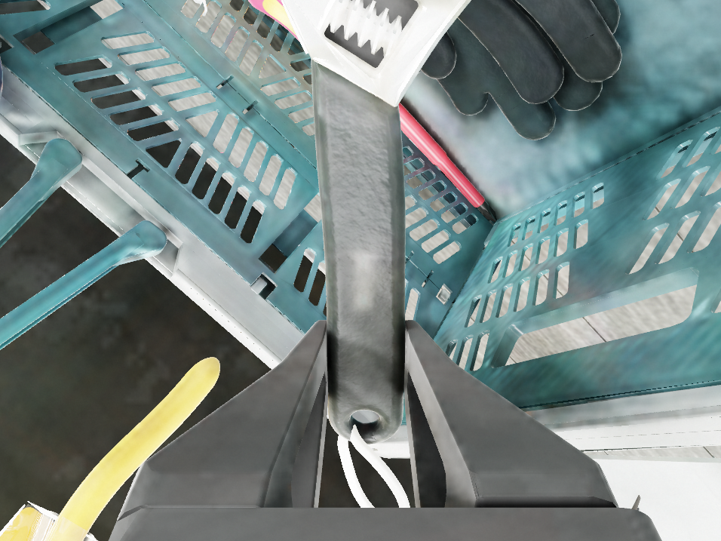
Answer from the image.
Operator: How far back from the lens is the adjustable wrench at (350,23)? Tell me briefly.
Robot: About 102 mm from the camera.
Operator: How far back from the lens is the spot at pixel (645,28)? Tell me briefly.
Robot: About 192 mm from the camera.
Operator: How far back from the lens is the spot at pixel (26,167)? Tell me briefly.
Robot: About 324 mm from the camera.
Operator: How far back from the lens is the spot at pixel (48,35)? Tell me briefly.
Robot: About 203 mm from the camera.
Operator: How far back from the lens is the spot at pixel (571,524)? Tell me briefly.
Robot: About 66 mm from the camera.
